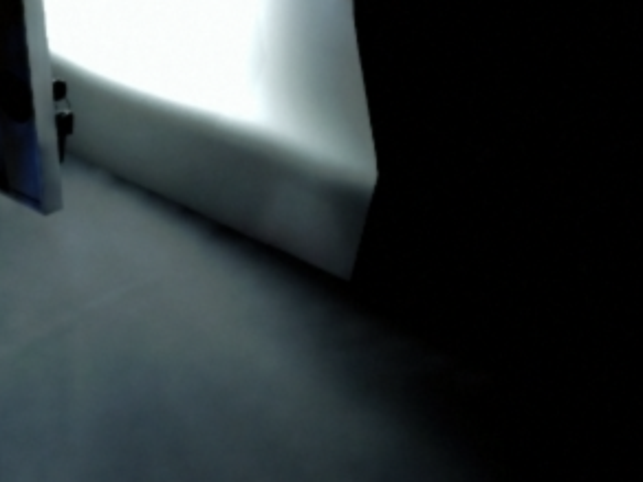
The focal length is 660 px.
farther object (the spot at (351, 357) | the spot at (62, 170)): The spot at (62, 170)
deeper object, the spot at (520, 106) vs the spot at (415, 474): The spot at (520, 106)
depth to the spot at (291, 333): 0.560m
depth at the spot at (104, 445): 0.450m
